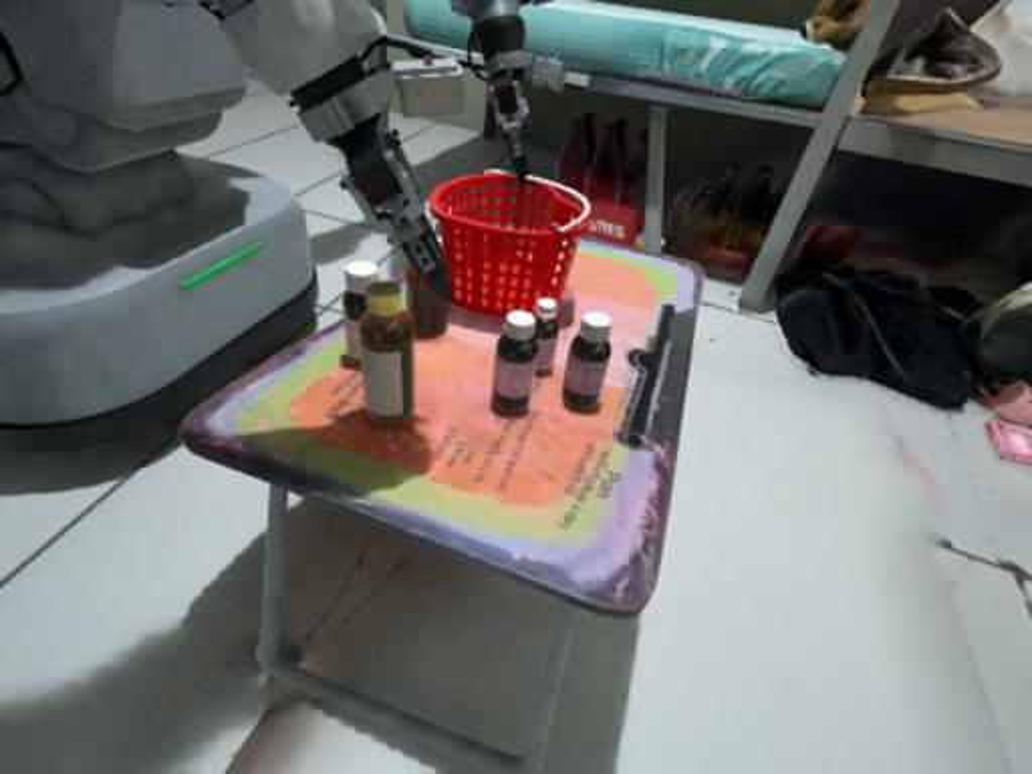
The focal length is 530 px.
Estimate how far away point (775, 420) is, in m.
1.03
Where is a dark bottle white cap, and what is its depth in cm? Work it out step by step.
Location: (579, 363)
Edges: (566, 367), (604, 376)
Size in pixels = √((604 − 566)² + (376 − 367)²) = 39 px
Actual size ≈ 4.0 cm
Distance from the camera = focal length × actual size ÷ size in pixels = 530 × 4.0 ÷ 39 = 54.4 cm
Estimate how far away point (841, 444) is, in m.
1.00
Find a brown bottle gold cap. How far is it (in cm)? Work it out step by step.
Location: (379, 388)
Edges: (361, 366), (414, 366)
Size in pixels = 414 − 361 = 53 px
Actual size ≈ 4.7 cm
Distance from the camera = focal length × actual size ÷ size in pixels = 530 × 4.7 ÷ 53 = 47.0 cm
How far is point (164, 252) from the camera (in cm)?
70.6
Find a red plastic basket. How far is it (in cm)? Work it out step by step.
Location: (478, 285)
Edges: (439, 230), (571, 260)
Size in pixels = √((571 − 439)² + (260 − 230)²) = 135 px
Actual size ≈ 16.2 cm
Distance from the camera = focal length × actual size ÷ size in pixels = 530 × 16.2 ÷ 135 = 63.6 cm
